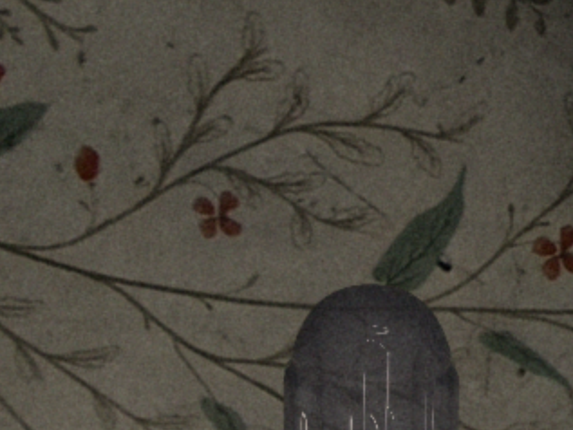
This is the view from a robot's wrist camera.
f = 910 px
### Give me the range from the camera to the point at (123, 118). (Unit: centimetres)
22.3 centimetres.

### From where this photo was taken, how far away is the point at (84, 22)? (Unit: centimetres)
21.9 centimetres.

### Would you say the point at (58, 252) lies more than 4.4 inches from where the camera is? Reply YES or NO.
YES.

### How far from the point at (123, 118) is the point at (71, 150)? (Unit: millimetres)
15 millimetres.

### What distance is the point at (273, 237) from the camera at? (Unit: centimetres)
22.8 centimetres.

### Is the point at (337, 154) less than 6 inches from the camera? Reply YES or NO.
NO.

